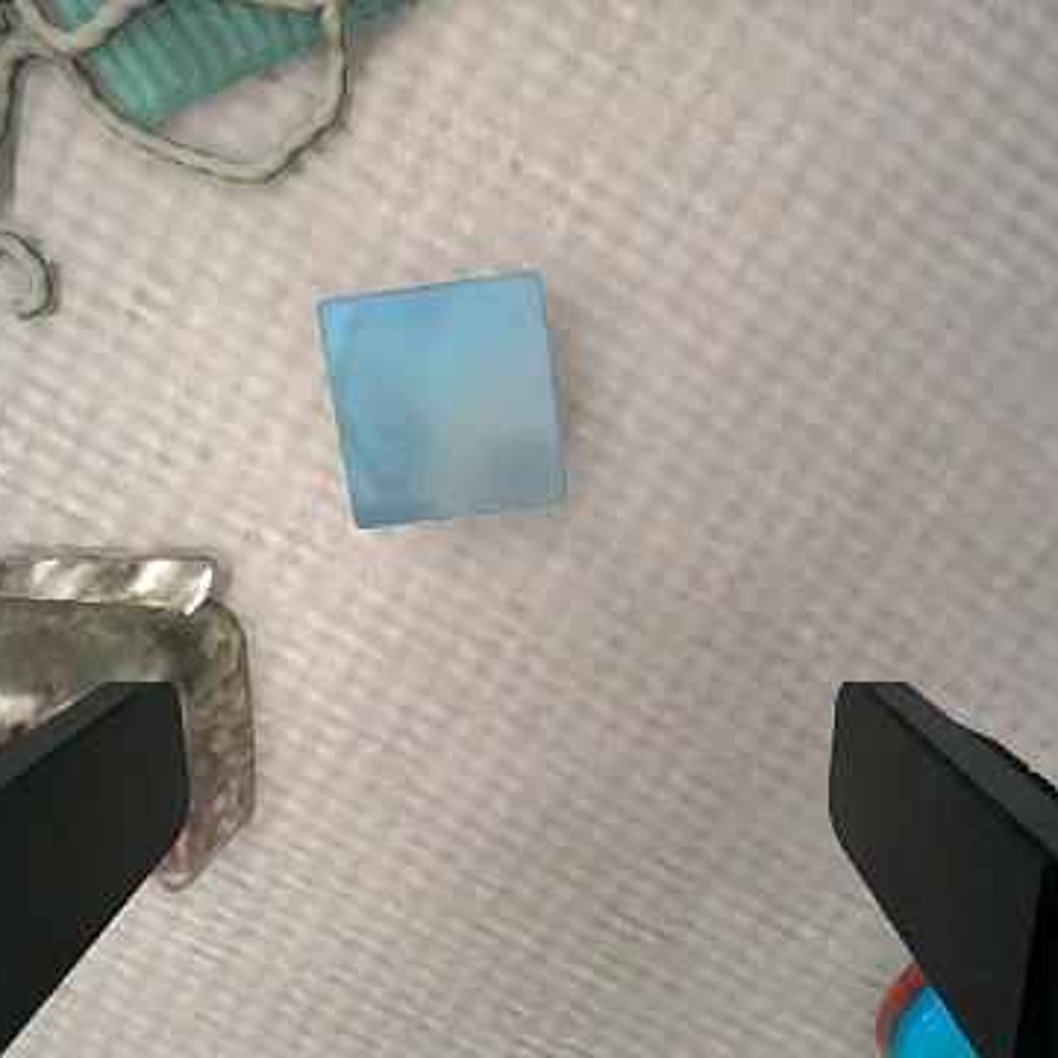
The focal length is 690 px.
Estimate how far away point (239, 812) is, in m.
0.218
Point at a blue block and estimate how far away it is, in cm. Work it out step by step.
Pixel: (459, 445)
Opposite edges: (427, 285), (460, 517)
Span in the image = sqrt((460 - 427)**2 + (517 - 285)**2) = 234 px
Physical span ~ 5.1 cm
Depth = focal length * physical span / span in the image = 690 * 5.1 / 234 = 15.0 cm
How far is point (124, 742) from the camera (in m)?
0.078
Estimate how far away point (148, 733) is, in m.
0.083
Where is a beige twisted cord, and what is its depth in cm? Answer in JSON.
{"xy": [45, 48], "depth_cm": 18.1}
